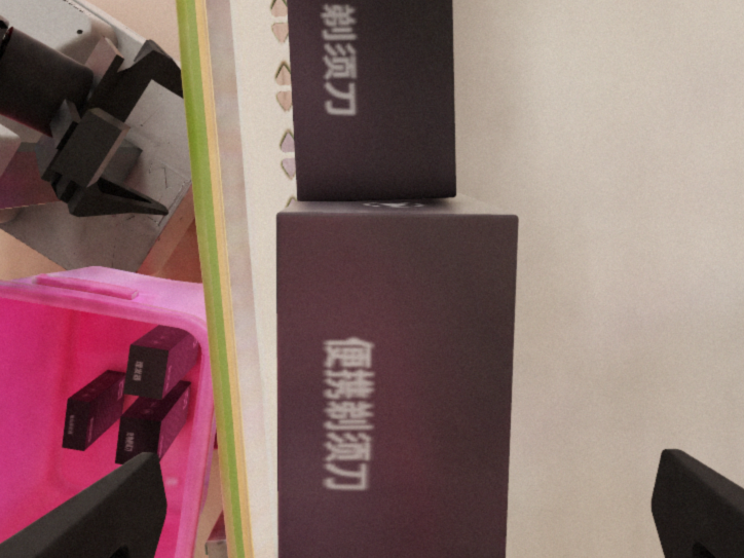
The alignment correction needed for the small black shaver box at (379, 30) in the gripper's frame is 0.6 centimetres to the left and 7.5 centimetres up.
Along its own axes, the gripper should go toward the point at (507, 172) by 3.8 centimetres to the right and 1.8 centimetres up.
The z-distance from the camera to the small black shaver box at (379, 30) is 12.6 centimetres.
